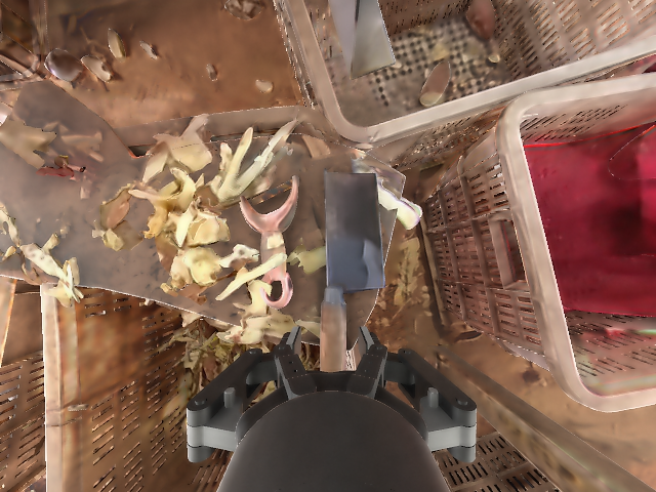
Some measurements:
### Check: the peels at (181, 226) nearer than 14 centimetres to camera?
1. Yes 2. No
2

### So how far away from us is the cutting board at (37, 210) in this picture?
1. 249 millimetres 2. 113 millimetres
1

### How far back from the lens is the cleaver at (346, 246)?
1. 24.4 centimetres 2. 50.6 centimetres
1

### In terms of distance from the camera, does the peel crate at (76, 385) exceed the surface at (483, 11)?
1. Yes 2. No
2

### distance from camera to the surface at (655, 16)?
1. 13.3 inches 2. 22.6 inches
1

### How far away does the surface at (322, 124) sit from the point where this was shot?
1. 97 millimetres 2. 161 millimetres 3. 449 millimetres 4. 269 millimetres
4

